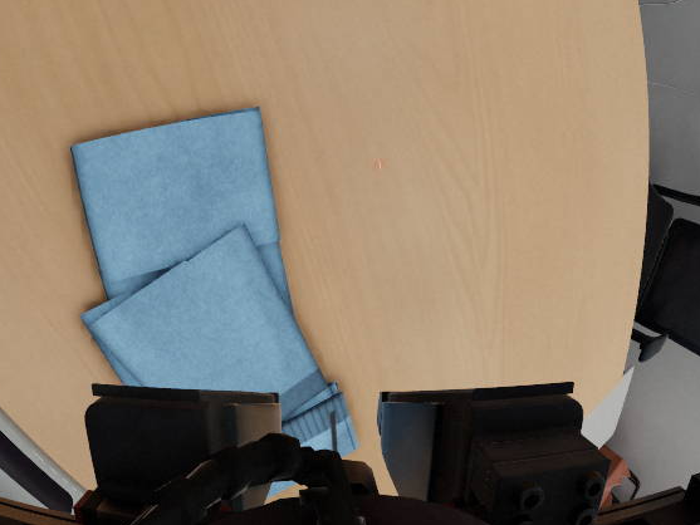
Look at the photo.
**Question:** Which one is more in the foreground, the point at column 21, row 389 or the point at column 527, row 495?
**Answer:** point at column 527, row 495

**Question:** How much distance separates the camera from the point at column 191, row 74? [millimeters] Leave out the unit.
**Answer:** 241

**Question:** Find the depth of the point at column 528, row 64. [millimeters] Leave out the unit.
**Answer:** 369

